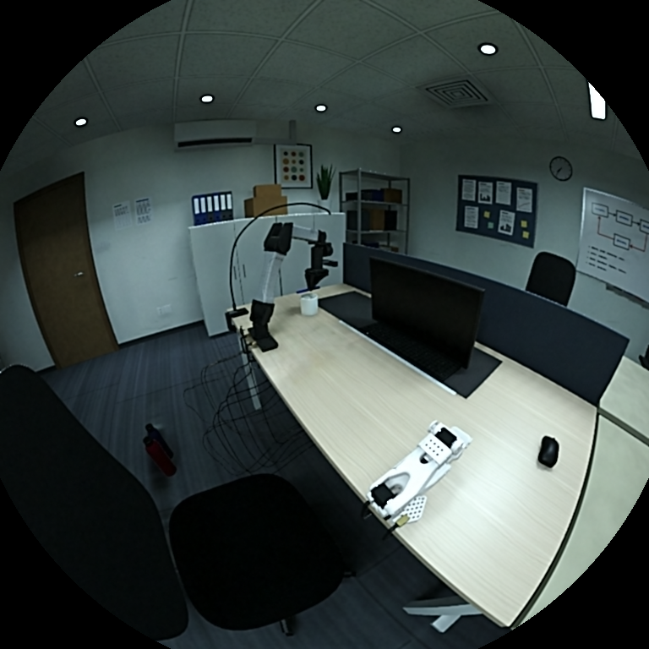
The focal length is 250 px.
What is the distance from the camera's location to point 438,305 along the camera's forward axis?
75.7 cm

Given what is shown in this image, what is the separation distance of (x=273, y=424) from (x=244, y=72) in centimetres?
263.0

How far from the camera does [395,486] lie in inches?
13.24

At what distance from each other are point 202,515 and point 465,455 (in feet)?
2.499

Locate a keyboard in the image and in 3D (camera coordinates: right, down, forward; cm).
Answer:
[419,356], at (33.6, 11.2, 82.6)

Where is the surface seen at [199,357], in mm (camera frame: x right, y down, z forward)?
(-1218, 324, 2177)

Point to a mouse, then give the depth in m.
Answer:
(549, 454), 0.366 m

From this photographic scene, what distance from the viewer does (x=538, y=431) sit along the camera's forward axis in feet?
1.539

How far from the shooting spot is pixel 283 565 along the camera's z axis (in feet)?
1.386

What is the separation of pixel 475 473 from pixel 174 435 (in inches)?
65.76

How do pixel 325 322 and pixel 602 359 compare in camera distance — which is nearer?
pixel 602 359

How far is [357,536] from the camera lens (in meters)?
0.829

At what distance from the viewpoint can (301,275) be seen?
282.2 centimetres

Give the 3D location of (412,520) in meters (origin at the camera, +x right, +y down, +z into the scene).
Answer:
(0.163, 0.363, 0.336)

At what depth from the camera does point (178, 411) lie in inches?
60.04

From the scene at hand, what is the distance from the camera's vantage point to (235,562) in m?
0.414

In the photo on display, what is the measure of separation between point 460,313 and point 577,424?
57.4cm

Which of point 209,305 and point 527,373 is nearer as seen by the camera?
point 527,373

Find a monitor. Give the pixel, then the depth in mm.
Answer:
[418,293], 813 mm

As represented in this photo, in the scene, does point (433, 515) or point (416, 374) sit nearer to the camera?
point (433, 515)
